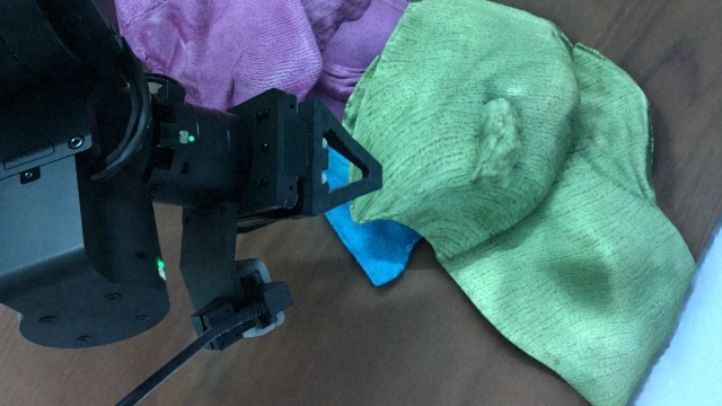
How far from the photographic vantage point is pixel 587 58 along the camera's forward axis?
497 millimetres

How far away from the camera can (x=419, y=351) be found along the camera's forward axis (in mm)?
487

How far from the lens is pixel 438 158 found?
0.446 m

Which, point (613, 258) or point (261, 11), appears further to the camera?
point (261, 11)

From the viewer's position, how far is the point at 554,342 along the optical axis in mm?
473

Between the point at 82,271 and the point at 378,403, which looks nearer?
the point at 82,271

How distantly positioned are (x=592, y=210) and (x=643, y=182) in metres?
0.059

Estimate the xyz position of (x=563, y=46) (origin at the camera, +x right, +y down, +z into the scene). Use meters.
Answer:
(0.164, -0.127, 0.492)

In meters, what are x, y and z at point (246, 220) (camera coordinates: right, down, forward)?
(-0.066, 0.010, 0.347)

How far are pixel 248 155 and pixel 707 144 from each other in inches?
15.71

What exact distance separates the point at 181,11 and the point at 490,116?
26.5 centimetres

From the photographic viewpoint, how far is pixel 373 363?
1.591 ft

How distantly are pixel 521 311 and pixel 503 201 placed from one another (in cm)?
9.6

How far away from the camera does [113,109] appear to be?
0.923 feet

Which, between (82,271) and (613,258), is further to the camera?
(613,258)

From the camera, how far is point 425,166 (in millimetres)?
448

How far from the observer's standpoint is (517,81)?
43.8cm

